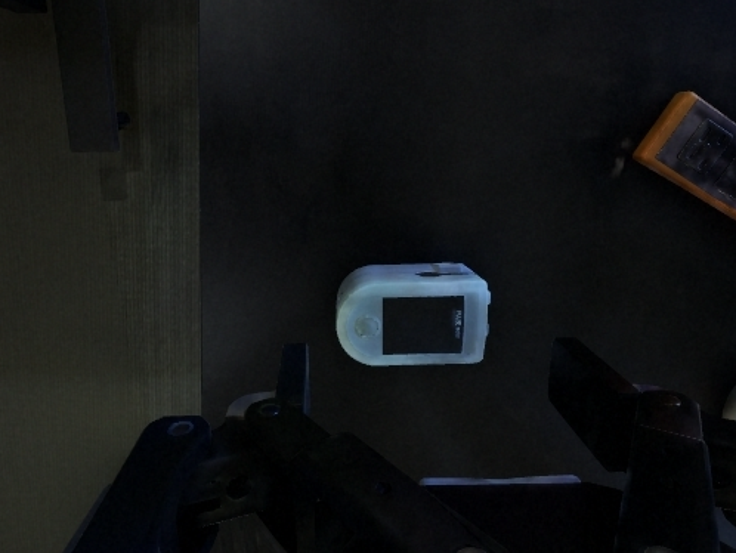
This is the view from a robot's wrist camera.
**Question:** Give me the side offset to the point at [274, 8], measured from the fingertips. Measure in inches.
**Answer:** 2.1 in left.

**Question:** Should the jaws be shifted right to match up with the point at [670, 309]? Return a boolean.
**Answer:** True

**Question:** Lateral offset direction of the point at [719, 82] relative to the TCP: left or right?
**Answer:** Right.

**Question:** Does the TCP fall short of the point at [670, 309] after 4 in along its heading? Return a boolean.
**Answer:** False

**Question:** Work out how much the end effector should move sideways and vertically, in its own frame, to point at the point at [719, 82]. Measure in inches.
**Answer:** 5.2 in right, 3.7 in up.

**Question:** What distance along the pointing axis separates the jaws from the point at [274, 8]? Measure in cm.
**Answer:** 6.6 cm.

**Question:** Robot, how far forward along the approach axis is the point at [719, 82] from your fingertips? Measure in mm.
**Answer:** 65 mm.

